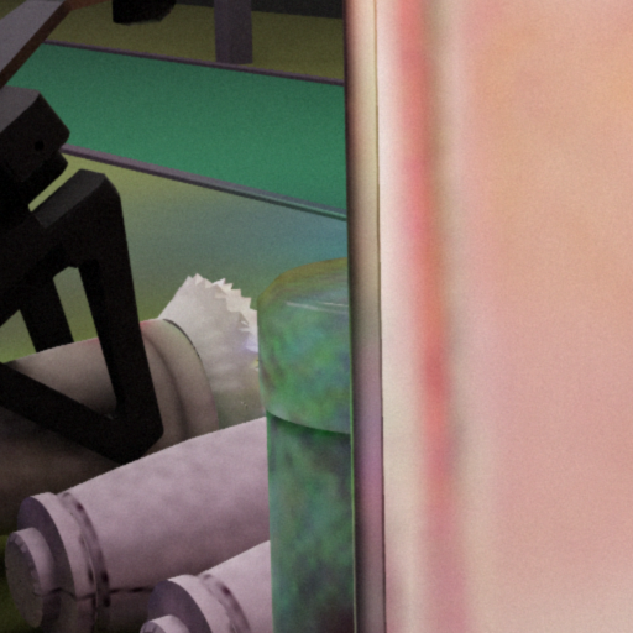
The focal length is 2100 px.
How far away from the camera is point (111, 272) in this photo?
1.783 feet

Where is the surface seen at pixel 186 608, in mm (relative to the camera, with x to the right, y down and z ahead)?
(-27, 61, 439)

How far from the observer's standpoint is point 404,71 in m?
0.275

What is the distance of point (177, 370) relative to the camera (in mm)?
580

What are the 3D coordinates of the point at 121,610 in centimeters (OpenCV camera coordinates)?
(-4.6, 7.0, 50.2)

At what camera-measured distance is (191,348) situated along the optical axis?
1.921ft

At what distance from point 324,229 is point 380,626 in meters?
0.829

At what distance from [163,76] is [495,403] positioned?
5.735 ft

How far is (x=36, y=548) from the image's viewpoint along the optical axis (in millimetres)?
499

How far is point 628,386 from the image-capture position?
0.993 ft

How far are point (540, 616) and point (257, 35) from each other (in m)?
2.206

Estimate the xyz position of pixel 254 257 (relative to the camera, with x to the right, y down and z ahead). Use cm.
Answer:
(-3.1, -2.9, 103.5)

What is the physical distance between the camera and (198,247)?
1066 mm

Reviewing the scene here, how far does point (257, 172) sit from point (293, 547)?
102.4 centimetres

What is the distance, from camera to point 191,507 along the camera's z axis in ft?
1.658

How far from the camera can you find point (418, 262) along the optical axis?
28.1 cm
